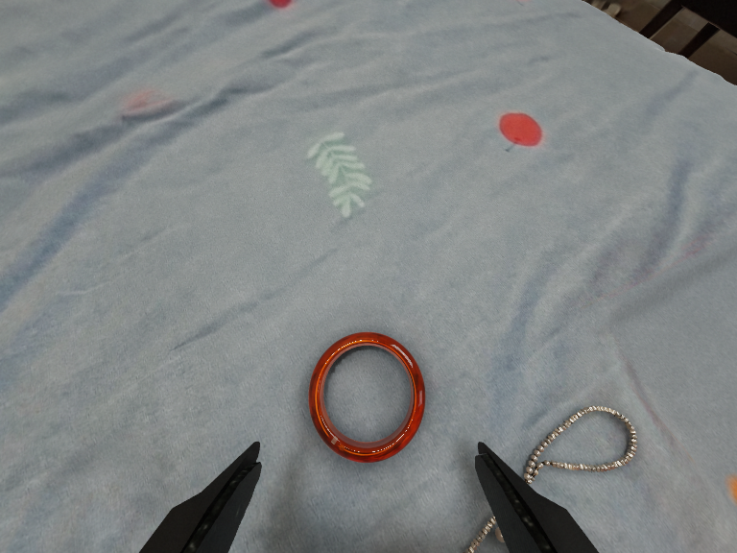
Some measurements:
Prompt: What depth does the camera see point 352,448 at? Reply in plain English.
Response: The distance between the lens and point 352,448 is 13.8 cm.

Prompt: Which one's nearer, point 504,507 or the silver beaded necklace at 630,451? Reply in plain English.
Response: Looking at point 504,507 and the silver beaded necklace at 630,451, what sits nearer the lens is point 504,507.

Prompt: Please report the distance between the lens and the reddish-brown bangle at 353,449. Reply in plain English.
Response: The estimated depth of the reddish-brown bangle at 353,449 from the camera is 13.7 cm.

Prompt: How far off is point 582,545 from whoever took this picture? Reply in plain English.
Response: Looking through the camera, point 582,545 is about 6.4 cm away.

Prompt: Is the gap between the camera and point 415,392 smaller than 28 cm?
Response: Yep.

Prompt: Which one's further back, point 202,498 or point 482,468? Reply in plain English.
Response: Comparing how far point 202,498 and point 482,468 are from the camera, the farther is point 482,468.

